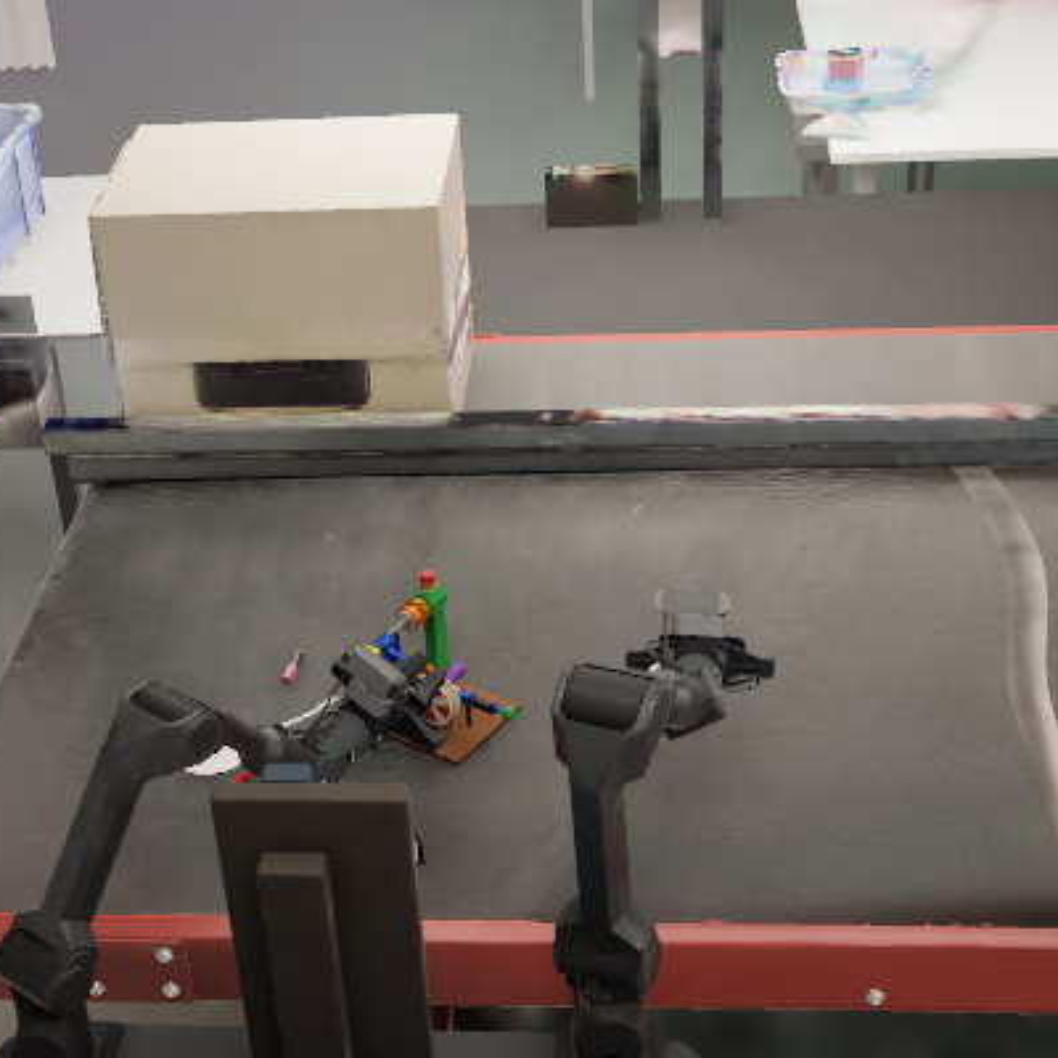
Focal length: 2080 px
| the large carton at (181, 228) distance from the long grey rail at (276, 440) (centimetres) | 34 |
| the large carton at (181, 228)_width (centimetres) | 56 |
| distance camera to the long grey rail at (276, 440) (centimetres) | 308 |
